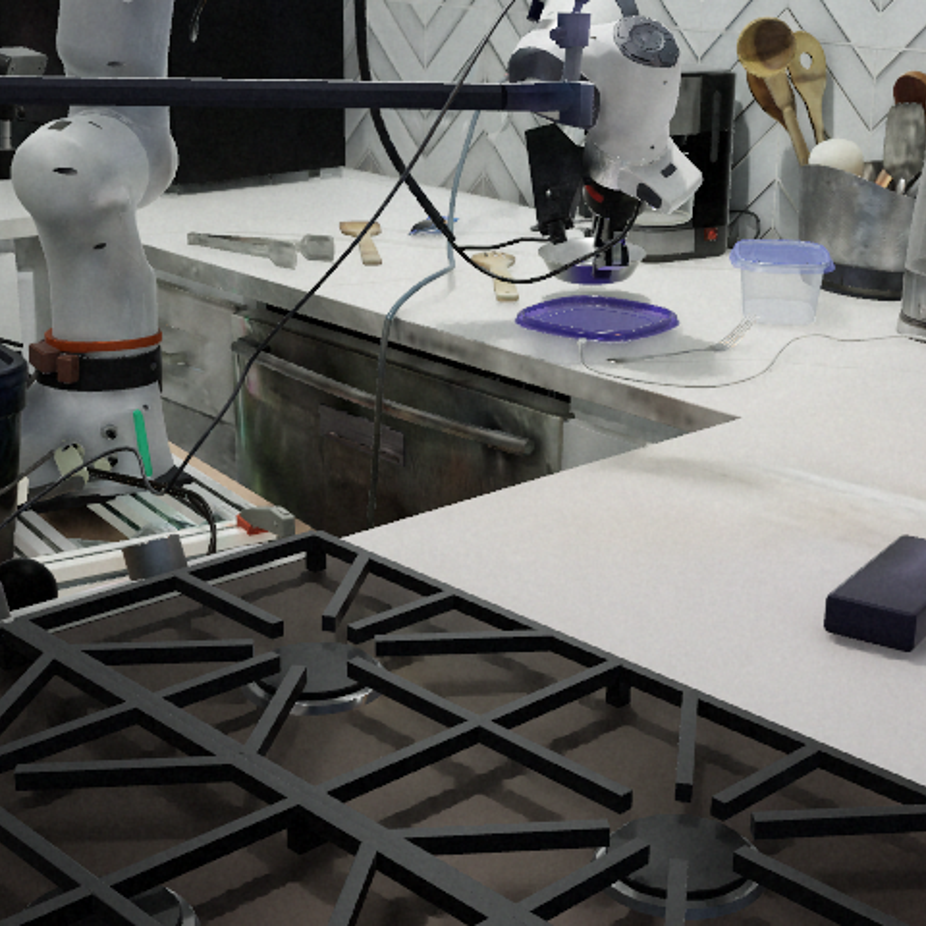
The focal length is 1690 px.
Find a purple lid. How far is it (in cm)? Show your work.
Position in the image: (653, 319)
Edges: (520, 309), (673, 328)
Size in pixels = √((673 - 520)² + (328 - 309)²) = 154 px
True size ≈ 17.9 cm
Distance from the camera = focal length · true size / size in pixels = 1690 · 17.9 / 154 = 196.4 cm
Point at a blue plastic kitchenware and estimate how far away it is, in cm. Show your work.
Position in the image: (768, 249)
Edges: (729, 256), (829, 256)
Size in pixels = 829 - 729 = 100 px
True size ≈ 11.8 cm
Distance from the camera = focal length · true size / size in pixels = 1690 · 11.8 / 100 = 199.4 cm
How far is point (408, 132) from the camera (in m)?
2.85
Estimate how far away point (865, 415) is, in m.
1.62
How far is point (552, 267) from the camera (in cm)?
200.5
